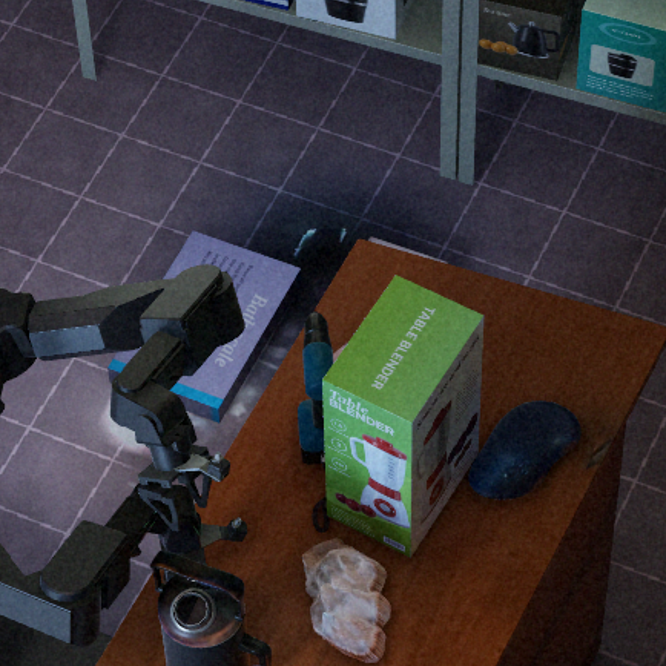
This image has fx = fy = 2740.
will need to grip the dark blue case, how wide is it 0.12 meters.
